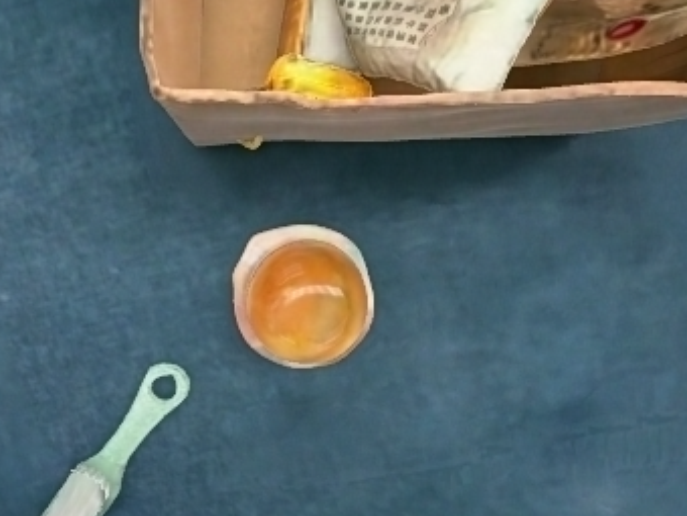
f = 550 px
- depth reading for the orange jelly cup @ column 304, row 316: 12.0in
- depth of the surface at column 9, row 294: 12.9in
- the surface at column 97, row 199 depth (from camera): 13.2in
- Euclidean the surface at column 576, row 217–the orange jelly cup @ column 304, row 316: 7.3in
- the surface at column 73, row 94 → the surface at column 97, row 199 length: 2.4in
